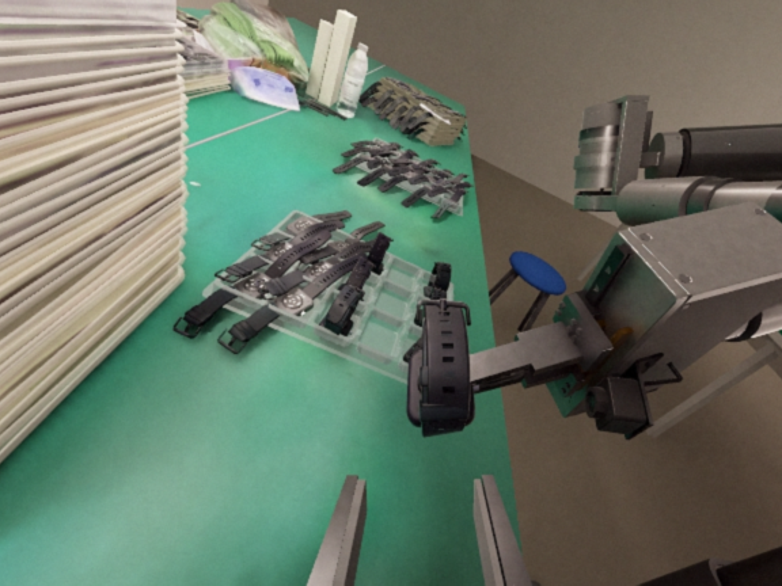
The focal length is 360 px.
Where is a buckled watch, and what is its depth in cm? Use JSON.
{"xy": [428, 377], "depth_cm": 16.1}
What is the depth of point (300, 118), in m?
0.978
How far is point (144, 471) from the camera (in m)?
0.275
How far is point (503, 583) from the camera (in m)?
0.093
